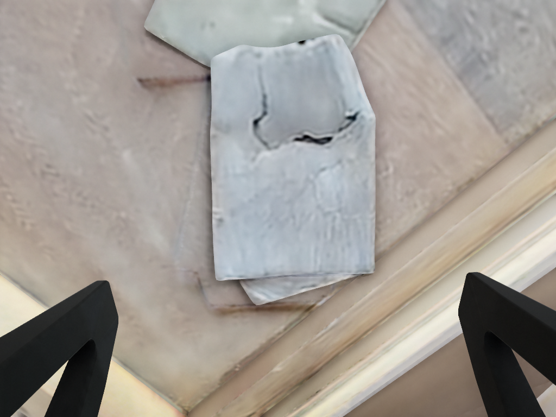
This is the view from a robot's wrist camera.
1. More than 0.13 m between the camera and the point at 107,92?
yes
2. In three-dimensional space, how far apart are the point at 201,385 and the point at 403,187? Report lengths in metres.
roughly 0.145 m
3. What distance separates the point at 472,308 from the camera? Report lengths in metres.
roughly 0.111 m
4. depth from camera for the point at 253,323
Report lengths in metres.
roughly 0.228 m
